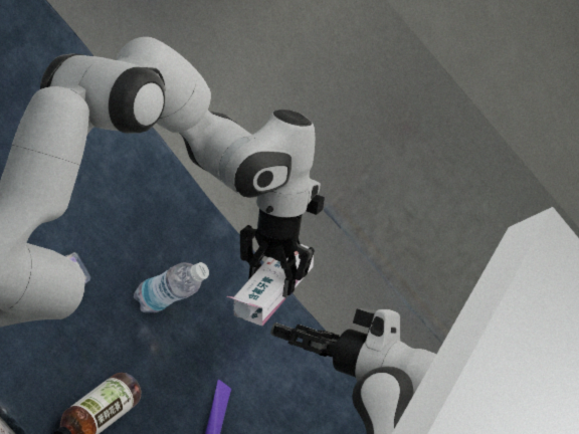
How far away from the viewer does the brown tea bottle at pixel (117, 393) sit? Roughly is fine. Write numbers in words.
fourteen feet
Check whether the distance from the camera to the clear water bottle at pixel (157, 294) exceeds 9 feet.
yes
In this image, is the surface at (246, 422) over 9.7 feet away from the camera?
yes
Work out how far the surface at (390, 269) is from the camera's viewpoint. Roughly is fine. Write numbers in words.
twenty-one feet
Under 38 feet from the camera, the surface at (414, 220)?
yes
